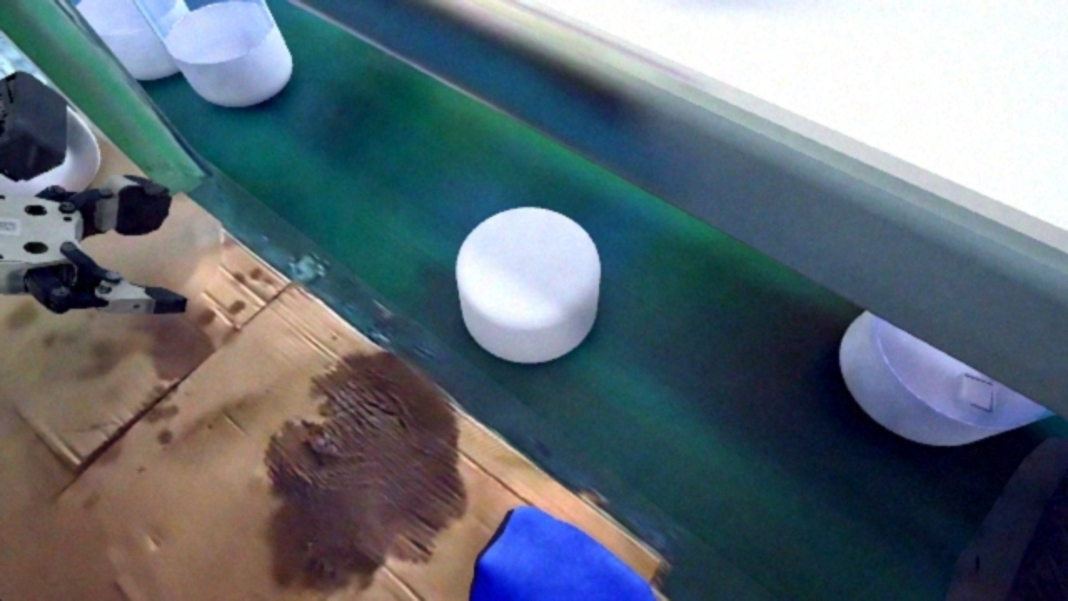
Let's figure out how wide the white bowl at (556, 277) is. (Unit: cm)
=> About 14.4 centimetres.
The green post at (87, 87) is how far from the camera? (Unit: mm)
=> About 522 millimetres.
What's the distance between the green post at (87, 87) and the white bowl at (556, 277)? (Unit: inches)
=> About 21.1 inches.
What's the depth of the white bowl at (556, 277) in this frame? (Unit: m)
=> About 0.498 metres.
